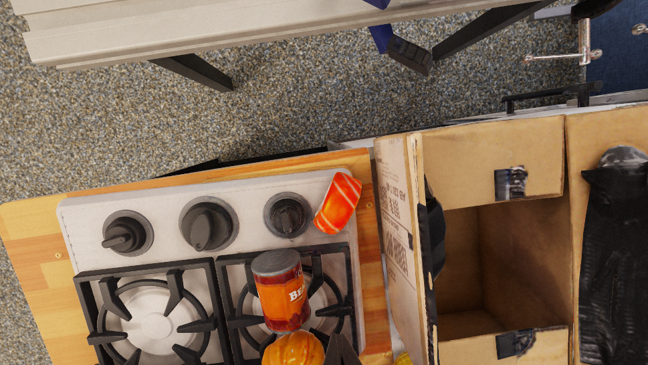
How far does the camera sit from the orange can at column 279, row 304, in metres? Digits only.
0.235
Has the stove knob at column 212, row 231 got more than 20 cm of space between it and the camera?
yes
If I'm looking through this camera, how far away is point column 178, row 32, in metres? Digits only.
0.232
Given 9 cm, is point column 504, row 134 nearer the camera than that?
no
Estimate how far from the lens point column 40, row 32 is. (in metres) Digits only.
0.227
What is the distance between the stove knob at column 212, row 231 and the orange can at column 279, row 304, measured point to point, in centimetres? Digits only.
9.5
